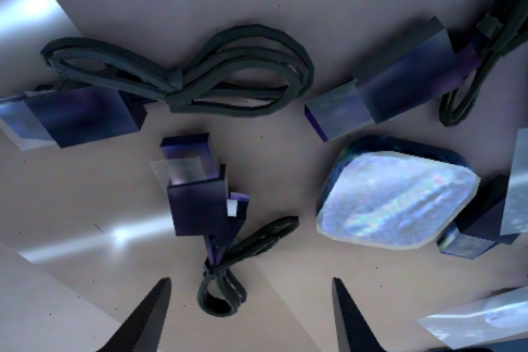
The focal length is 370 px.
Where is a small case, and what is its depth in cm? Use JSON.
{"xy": [395, 172], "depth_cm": 9.7}
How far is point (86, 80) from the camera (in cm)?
7.8
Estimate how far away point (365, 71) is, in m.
0.08
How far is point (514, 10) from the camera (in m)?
0.07
